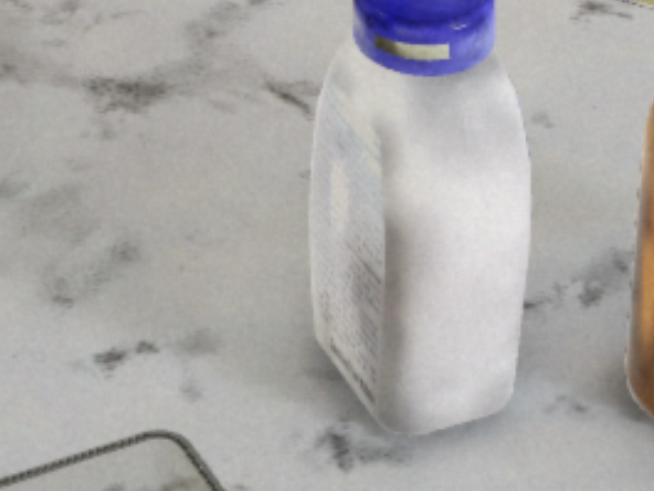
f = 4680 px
Estimate depth: the point at <583, 117>. Use cm. Answer in JSON.
Answer:
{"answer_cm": 148}
Please estimate how far the white bottle at pixel <415, 292> lies from the point at <551, 437>. Use cm. Answer in JSON.
Answer:
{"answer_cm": 7}
In this photo, does the point at <65, 376> lie less than 200 cm from the point the shot was taken from? Answer in JSON.
Answer:
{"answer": true}
From the camera, how far is the white bottle at pixel <415, 292> in cm? Answer in JSON.
Answer:
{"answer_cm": 132}
At what distance from the camera does the point at <183, 107> appear in cm? Answer in JSON.
Answer:
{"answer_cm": 148}
